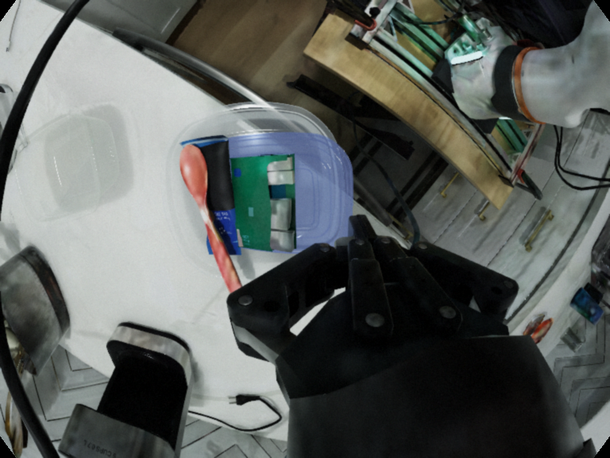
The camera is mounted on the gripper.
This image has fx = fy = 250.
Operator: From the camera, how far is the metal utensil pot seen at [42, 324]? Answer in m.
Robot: 0.23 metres
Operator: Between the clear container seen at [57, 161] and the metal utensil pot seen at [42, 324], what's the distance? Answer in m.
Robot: 0.26 metres
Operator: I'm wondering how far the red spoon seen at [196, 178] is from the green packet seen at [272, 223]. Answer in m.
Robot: 0.08 metres
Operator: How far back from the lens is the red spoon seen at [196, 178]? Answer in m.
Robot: 0.22 metres
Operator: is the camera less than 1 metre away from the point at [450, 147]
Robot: yes
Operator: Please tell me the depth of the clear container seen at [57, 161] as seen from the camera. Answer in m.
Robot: 0.21 metres
